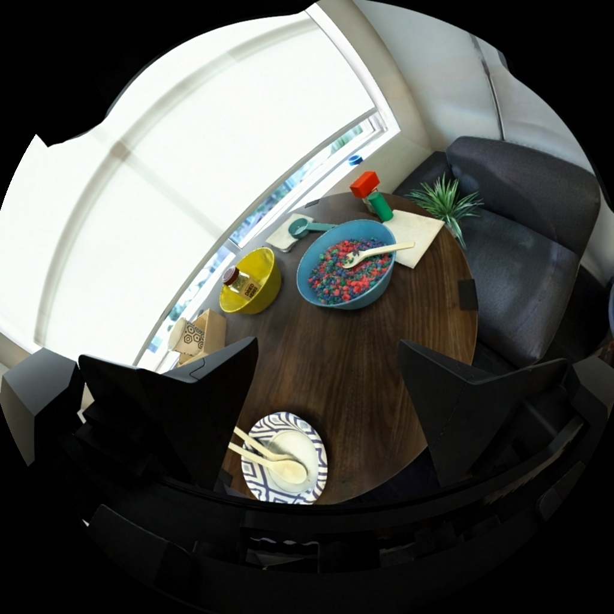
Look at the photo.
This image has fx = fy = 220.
### Where along the depth axis is the red block located at (x=364, y=181), counting from the camera?
Options: 20.5 centimetres | 38.0 centimetres | 11.1 centimetres
38.0 centimetres

### Say the depth of the blue bowl located at (x=326, y=241).
Options: 62.6 centimetres | 40.4 centimetres
40.4 centimetres

### Measure how much further back the potted plant located at (x=455, y=230) is relative to the patterned paper cup located at (x=192, y=335).
Options: 37.8 centimetres | 21.1 centimetres
37.8 centimetres

### Give me the depth of the spoon located at (x=394, y=248).
Options: 28.2 centimetres | 15.7 centimetres
28.2 centimetres

### Along the viewing direction, how far away is the green cylinder located at (x=377, y=204)?
Options: 17.6 centimetres | 8.0 centimetres | 85.0 centimetres | 38.7 centimetres
38.7 centimetres

